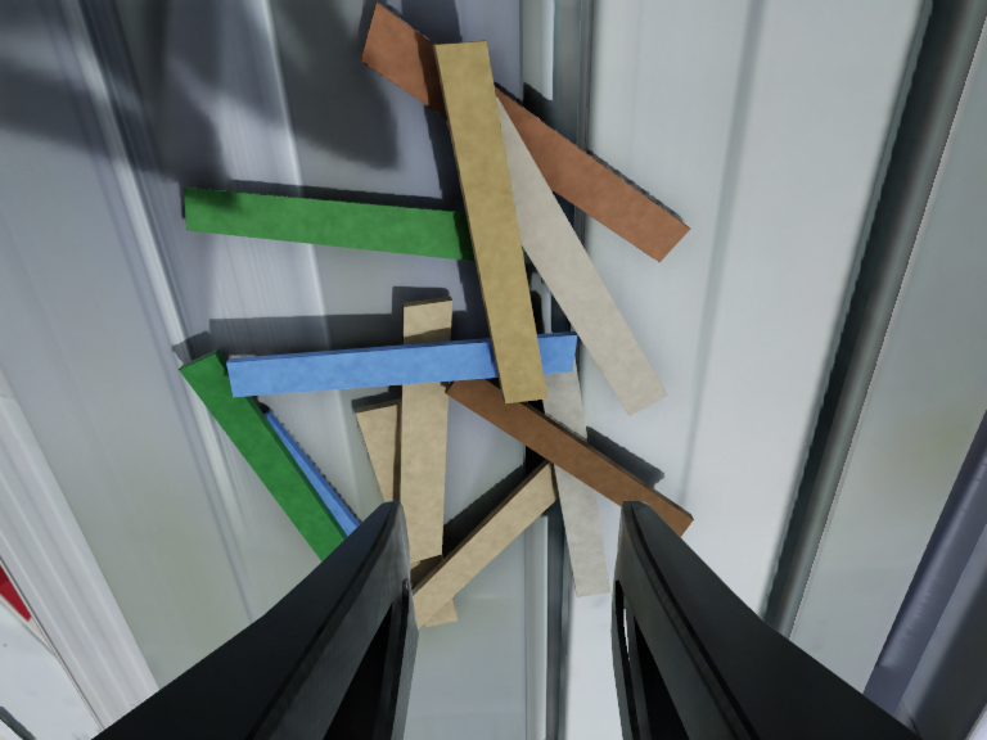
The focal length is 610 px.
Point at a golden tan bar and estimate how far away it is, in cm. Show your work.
Pixel: (495, 264)
Edge pixels: (459, 42), (521, 401)
Size in pixels = √((521 - 459)² + (401 - 42)²) = 364 px
Real size ≈ 8.2 cm
Distance = focal length · real size / size in pixels = 610 · 8.2 / 364 = 13.7 cm
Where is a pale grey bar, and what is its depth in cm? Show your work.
Pixel: (590, 324)
Edge pixels: (537, 271), (582, 245)
Size in pixels = √((582 - 537)² + (271 - 245)²) = 52 px
Real size ≈ 1.2 cm
Distance = focal length · real size / size in pixels = 610 · 1.2 / 52 = 14.1 cm
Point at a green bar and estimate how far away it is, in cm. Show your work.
Pixel: (206, 206)
Edge pixels: (327, 245), (332, 200)
Size in pixels = √((332 - 327)² + (245 - 200)²) = 45 px
Real size ≈ 1.0 cm
Distance = focal length · real size / size in pixels = 610 · 1.0 / 45 = 13.6 cm
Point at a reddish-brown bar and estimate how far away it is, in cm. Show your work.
Pixel: (567, 162)
Edge pixels: (564, 198), (593, 158)
Size in pixels = √((593 - 564)² + (198 - 158)²) = 49 px
Real size ≈ 1.1 cm
Distance = focal length · real size / size in pixels = 610 · 1.1 / 49 = 13.7 cm
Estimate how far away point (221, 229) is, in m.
0.139
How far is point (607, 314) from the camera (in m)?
0.151
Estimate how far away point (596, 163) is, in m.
0.136
